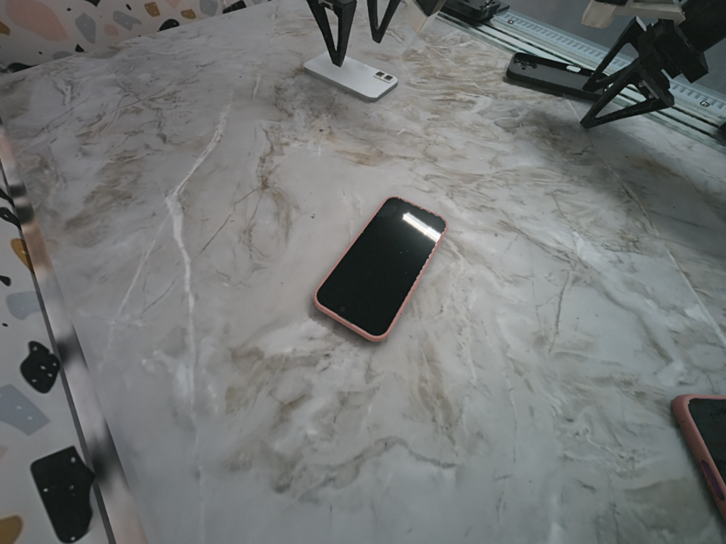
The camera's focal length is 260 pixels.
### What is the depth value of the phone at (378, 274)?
Around 236 mm.

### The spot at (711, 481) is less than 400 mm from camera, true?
yes

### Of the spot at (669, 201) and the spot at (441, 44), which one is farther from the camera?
The spot at (441, 44) sits farther back.

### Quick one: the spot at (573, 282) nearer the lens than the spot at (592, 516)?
no

